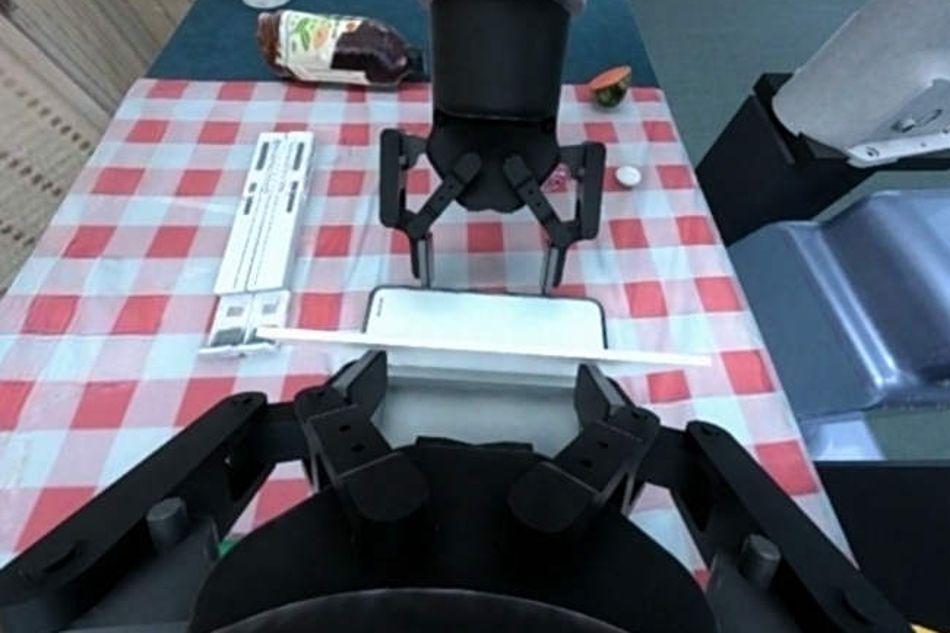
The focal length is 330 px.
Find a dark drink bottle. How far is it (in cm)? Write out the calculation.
Location: (297, 51)
Edge pixels: (258, 42), (407, 53)
Size in the image = √((407 − 258)² + (53 − 42)²) = 149 px
Physical size ≈ 18.0 cm
Distance from the camera = focal length × physical size / size in the image = 330 × 18.0 / 149 = 39.9 cm
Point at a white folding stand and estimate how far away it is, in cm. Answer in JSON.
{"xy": [256, 290], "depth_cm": 30.7}
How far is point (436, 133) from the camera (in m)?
0.19
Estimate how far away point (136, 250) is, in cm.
33.2
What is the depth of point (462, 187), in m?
0.20
